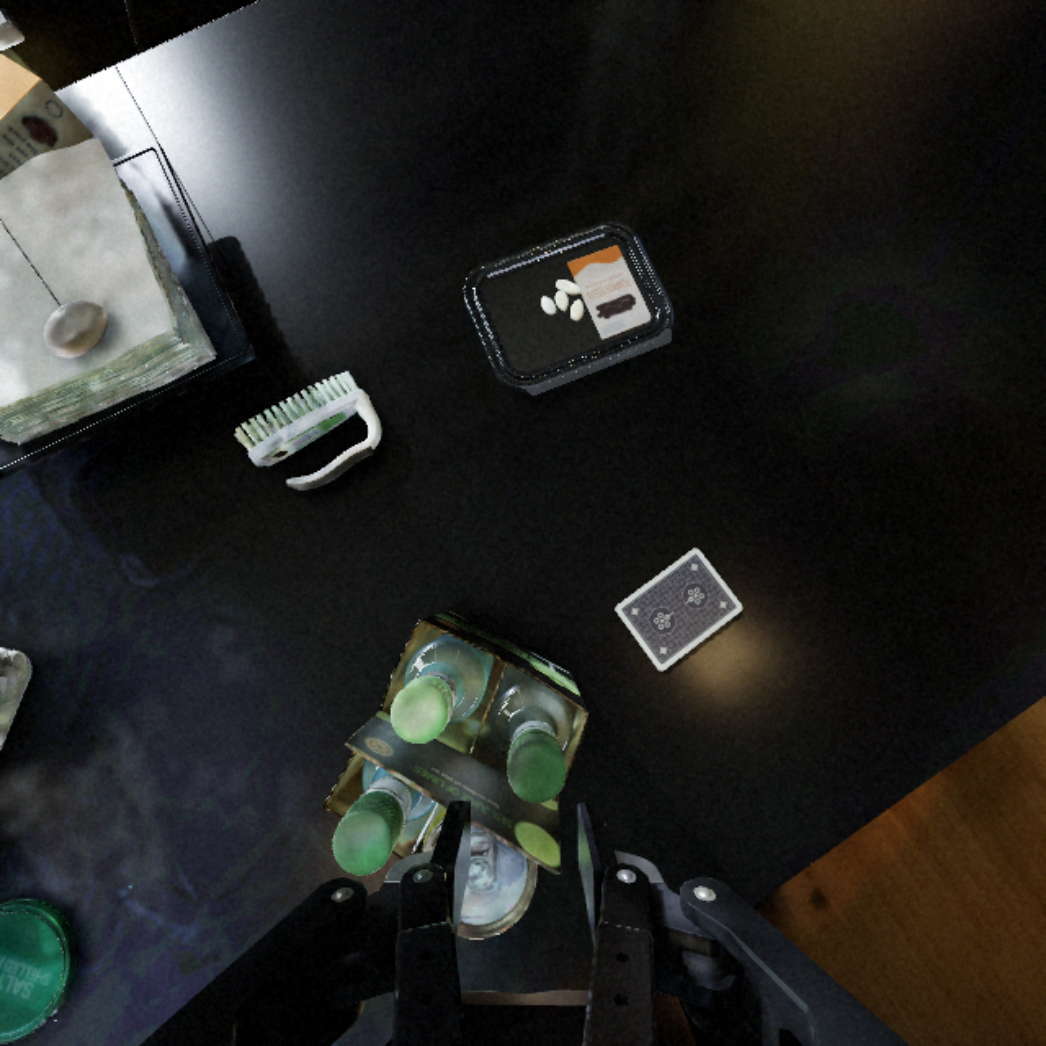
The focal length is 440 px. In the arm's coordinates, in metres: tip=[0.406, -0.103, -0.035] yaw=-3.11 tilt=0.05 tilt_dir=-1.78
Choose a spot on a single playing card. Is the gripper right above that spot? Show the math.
Single playing card: at (667, 612)
Spot straight below the gripper: (523, 793)
Gap right in the picture ≈ 0.121 m
Gap up in the picture ≈ 0.068 m
Picture right, in the arm's axes = (cos(yaw), sin(yaw)) = (cos(-3.11), sin(-3.11)) = (-1.000, -0.032)
Picture up, in the arm's axes = (-sin(yaw), cos(yaw)) = (0.032, -1.000)
Move = gap right × picture right + gap up × picture up = 0.121 × (-1.000, -0.032) + 0.068 × (0.032, -1.000) = (-0.119, -0.072) m
Goal = tip + move = (0.406, -0.103) + (-0.119, -0.072) = (0.287, -0.175) m
Length of the move = √((-0.119)² + (-0.072)²) = 0.139 m
Lined up (within 0.02 m)? 0.139 ≥ 0.02, so no
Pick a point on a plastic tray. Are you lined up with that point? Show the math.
Plastic tray: at (626, 285)
Spot straight below the gripper: (523, 793)
Gap right in the picture ≈ 0.099 m
Gap up in the picture ≈ 0.365 m
Picture right, in the arm's axes = (cos(yaw), sin(yaw)) = (cos(-3.11), sin(-3.11)) = (-1.000, -0.032)
Picture up, in the arm's axes = (-sin(yaw), cos(yaw)) = (0.032, -1.000)
Move = gap right × picture right + gap up × picture up = 0.099 × (-1.000, -0.032) + 0.365 × (0.032, -1.000) = (-0.087, -0.368) m
Goal = tip + move = (0.406, -0.103) + (-0.087, -0.368) = (0.319, -0.471) m
Length of the move = √((-0.087)² + (-0.368)²) = 0.378 m
Lined up (within 0.02 m)? 0.378 ≥ 0.02, so no
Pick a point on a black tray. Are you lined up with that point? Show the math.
Black tray: at (223, 321)
Spot straight below the gripper: (523, 793)
Gap right in the picture ≈ -0.242 m
Gap up in the picture ≈ 0.303 m
Picture right, in the arm's axes = (cos(yaw), sin(yaw)) = (cos(-3.11), sin(-3.11)) = (-1.000, -0.032)
Picture up, in the arm's axes = (-sin(yaw), cos(yaw)) = (0.032, -1.000)
Move = gap right × picture right + gap up × picture up = -0.242 × (-1.000, -0.032) + 0.303 × (0.032, -1.000) = (0.252, -0.295) m
Goal = tip + move = (0.406, -0.103) + (0.252, -0.295) = (0.658, -0.398) m
Length of the move = √(0.252² + (-0.295)²) = 0.388 m
Lined up (within 0.02 m)? 0.388 ≥ 0.02, so no
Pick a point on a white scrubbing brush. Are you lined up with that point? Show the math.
White scrubbing brush: at (280, 440)
Spot straight below the gripper: (523, 793)
Gap right in the picture ≈ -0.188 m
Gap up in the picture ≈ 0.202 m
Picture right, in the arm's axes = (cos(yaw), sin(yaw)) = (cos(-3.11), sin(-3.11)) = (-1.000, -0.032)
Picture up, in the arm's axes = (-sin(yaw), cos(yaw)) = (0.032, -1.000)
Move = gap right × picture right + gap up × picture up = -0.188 × (-1.000, -0.032) + 0.202 × (0.032, -1.000) = (0.194, -0.196) m
Goal = tip + move = (0.406, -0.103) + (0.194, -0.196) = (0.600, -0.299) m
Length of the move = √(0.194² + (-0.196)²) = 0.276 m
Lined up (within 0.02 m)? 0.276 ≥ 0.02, so no
